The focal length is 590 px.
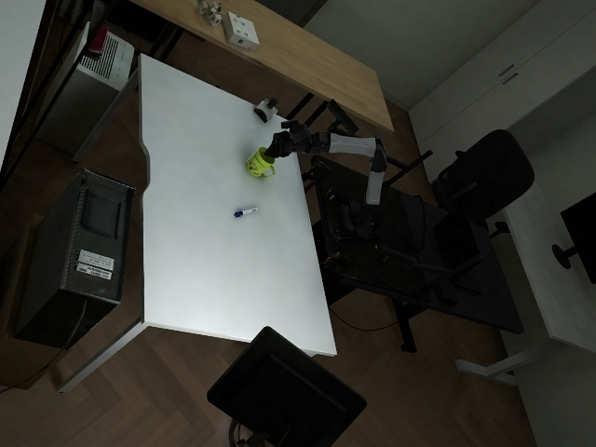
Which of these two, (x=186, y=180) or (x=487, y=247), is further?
(x=487, y=247)

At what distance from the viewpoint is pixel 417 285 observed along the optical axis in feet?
9.137

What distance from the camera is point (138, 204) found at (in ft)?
9.661

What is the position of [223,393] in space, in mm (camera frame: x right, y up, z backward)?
(-179, -412, -1428)

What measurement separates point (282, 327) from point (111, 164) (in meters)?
1.399

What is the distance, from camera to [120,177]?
296.1cm

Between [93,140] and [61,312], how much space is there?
126.5cm

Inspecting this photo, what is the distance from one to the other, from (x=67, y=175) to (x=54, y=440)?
1214 millimetres

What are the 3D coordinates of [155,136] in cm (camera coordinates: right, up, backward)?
(-53.3, 32.7, -220.1)

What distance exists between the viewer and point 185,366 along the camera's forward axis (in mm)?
2634

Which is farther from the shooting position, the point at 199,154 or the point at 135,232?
the point at 135,232

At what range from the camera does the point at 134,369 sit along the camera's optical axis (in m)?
2.462

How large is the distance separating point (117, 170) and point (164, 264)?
4.023ft

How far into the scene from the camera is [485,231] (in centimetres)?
360.1

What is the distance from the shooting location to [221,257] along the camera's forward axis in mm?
2099

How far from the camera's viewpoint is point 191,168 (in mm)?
2239

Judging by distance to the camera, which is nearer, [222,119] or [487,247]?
[222,119]
